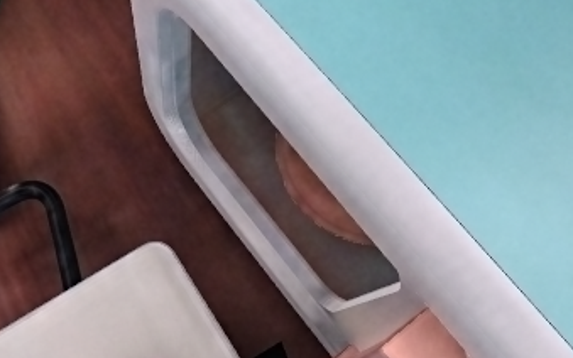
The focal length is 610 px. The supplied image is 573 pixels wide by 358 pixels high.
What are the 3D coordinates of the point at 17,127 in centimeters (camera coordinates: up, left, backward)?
(2.5, 12.9, -27.8)

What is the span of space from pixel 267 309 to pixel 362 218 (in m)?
0.142

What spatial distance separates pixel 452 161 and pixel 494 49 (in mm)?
29

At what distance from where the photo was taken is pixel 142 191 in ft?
0.912

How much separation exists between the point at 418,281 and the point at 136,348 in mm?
75

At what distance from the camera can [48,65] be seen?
0.949 feet

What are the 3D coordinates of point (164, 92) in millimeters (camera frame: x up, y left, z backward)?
(32, 45, -221)

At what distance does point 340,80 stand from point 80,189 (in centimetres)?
17.5

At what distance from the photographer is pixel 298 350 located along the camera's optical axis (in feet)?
0.880

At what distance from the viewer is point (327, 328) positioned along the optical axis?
246 mm

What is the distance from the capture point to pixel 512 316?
0.130 m

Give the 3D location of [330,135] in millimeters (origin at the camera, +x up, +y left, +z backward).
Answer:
(9, -9, -136)

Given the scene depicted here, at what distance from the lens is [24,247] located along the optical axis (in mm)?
262

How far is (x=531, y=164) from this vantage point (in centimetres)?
13.9

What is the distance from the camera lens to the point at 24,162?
10.75 inches

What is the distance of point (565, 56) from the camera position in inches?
5.83
